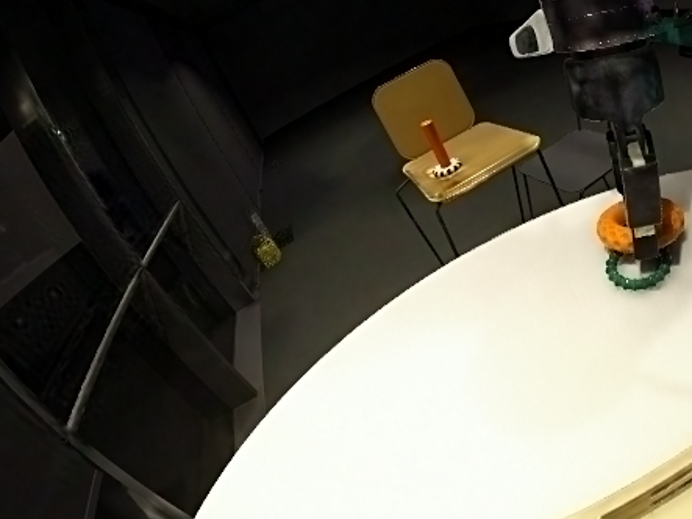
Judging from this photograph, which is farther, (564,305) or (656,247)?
(564,305)

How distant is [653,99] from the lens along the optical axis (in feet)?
0.782

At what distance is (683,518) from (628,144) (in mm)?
257

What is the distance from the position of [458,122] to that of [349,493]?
1585 millimetres

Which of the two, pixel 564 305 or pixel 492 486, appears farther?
pixel 564 305

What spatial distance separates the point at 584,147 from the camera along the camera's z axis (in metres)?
1.678

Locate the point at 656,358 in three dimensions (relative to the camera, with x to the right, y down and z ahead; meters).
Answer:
(0.224, 0.081, 0.259)

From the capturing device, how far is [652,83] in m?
0.234

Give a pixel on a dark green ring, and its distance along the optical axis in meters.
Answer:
[639, 283], 0.305 meters

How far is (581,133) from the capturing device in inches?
70.33

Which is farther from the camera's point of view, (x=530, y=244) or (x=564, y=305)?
(x=530, y=244)

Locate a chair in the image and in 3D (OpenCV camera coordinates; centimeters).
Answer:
[413, 94], at (25.4, -64.8, 161.5)

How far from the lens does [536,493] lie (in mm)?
245

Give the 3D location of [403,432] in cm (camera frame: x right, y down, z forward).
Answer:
(4.4, 14.7, 34.9)

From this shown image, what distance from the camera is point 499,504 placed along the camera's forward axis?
10.03 inches

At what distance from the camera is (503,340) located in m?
0.365

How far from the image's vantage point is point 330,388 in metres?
0.440

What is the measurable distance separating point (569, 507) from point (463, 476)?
0.084m

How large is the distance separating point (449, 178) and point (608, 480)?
1.253 metres
